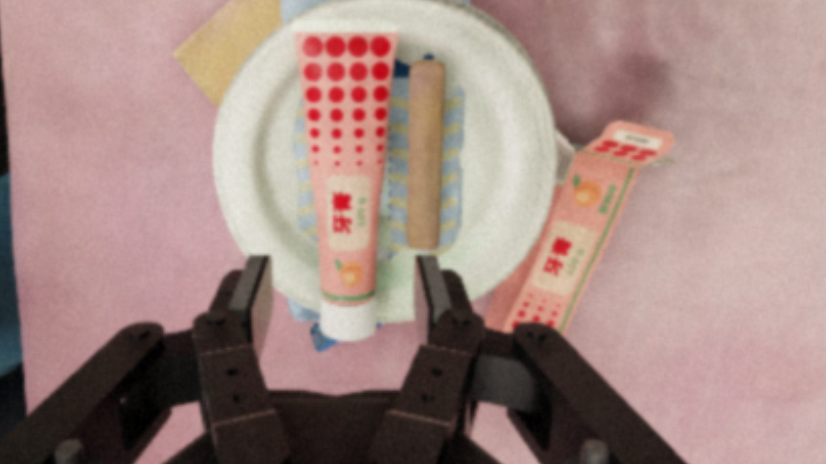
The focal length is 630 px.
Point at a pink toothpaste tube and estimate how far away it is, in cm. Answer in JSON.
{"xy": [326, 52], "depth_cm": 30.8}
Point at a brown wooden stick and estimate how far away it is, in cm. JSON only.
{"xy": [420, 72], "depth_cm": 31.4}
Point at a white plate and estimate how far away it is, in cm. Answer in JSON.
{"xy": [499, 236], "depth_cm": 34.3}
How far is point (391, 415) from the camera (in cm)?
12.0
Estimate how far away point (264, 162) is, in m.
0.340
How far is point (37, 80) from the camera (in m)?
0.432
